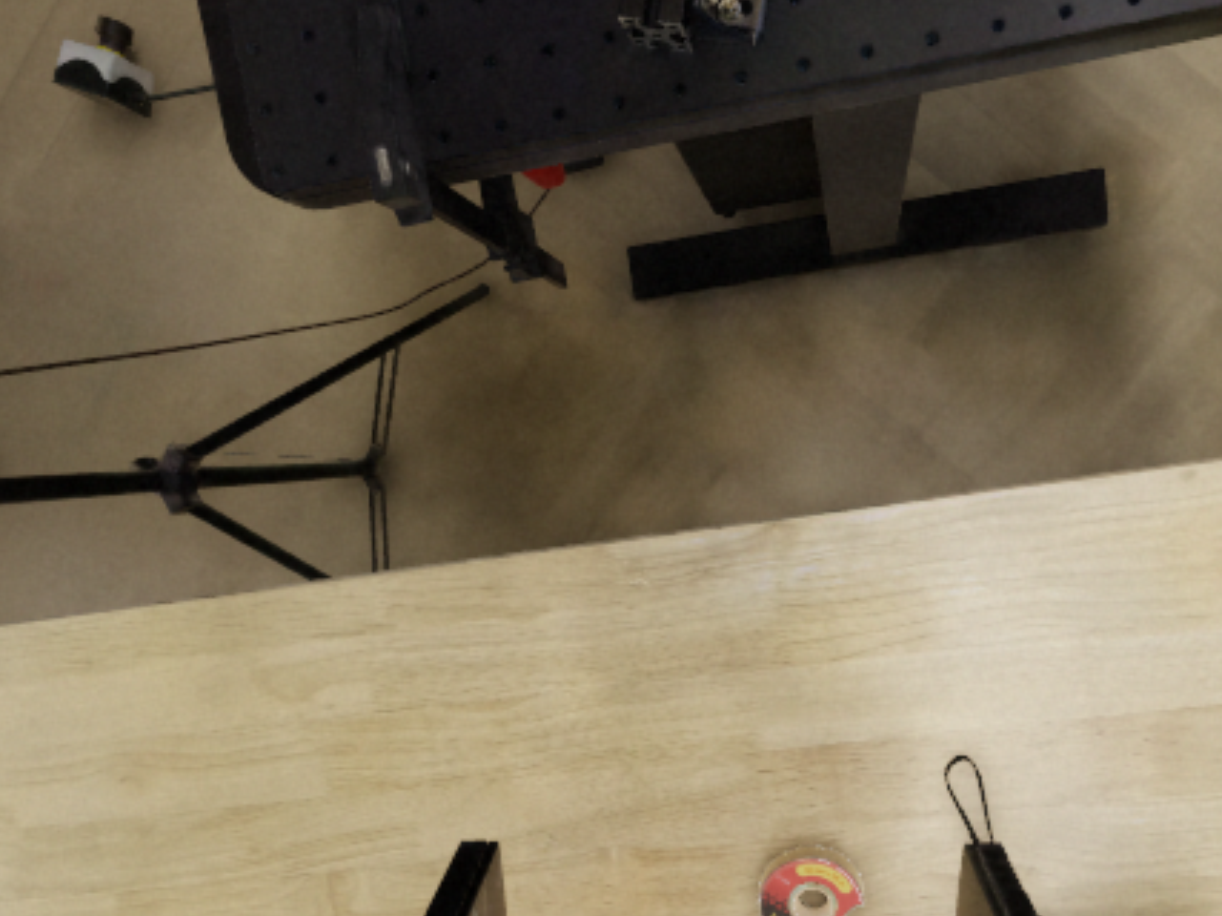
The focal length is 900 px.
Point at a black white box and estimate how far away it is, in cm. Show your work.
Position in the image: (78, 64)
Endpoints: (98, 102), (125, 23)
Size in the image = √((125 − 98)² + (102 − 23)²) = 83 px
Physical size ≈ 10.8 cm
Depth = focal length × physical size / size in the image = 900 × 10.8 / 83 = 117.1 cm
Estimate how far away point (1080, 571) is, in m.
0.515
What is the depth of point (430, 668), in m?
0.566
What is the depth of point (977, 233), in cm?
107.2
